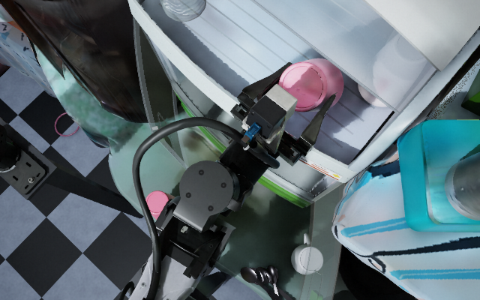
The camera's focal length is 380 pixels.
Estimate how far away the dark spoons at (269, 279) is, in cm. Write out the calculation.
Physical size ≈ 6.1 cm
Edges: (263, 288), (276, 270)
Apparent size = √((276 − 263)² + (288 − 270)²) = 22 px
Distance from the camera = focal length × physical size / apparent size = 380 × 6.1 / 22 = 105.4 cm
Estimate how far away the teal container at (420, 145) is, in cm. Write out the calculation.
Physical size ≈ 12.4 cm
Edges: (438, 119), (438, 231)
Apparent size = 231 − 119 = 112 px
Distance from the camera = focal length × physical size / apparent size = 380 × 12.4 / 112 = 42.1 cm
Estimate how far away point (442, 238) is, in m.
0.452
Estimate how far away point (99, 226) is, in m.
1.961
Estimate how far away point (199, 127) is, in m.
1.116
